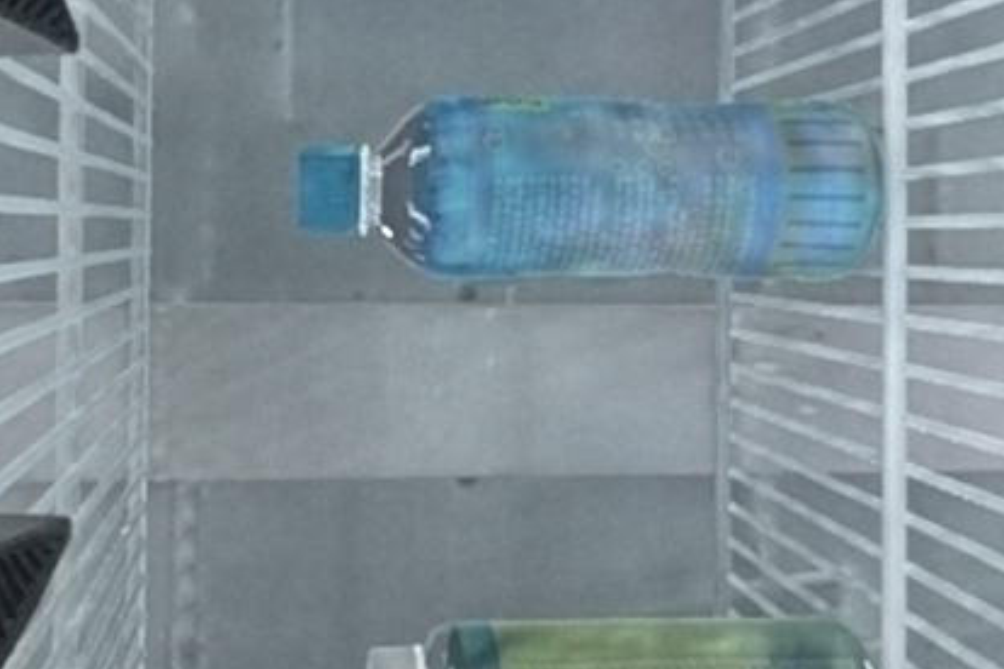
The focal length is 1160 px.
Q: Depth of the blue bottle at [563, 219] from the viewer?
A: 39.1 centimetres.
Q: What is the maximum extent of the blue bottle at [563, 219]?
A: 18.2 centimetres.
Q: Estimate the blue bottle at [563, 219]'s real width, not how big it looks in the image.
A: 6.2 centimetres.
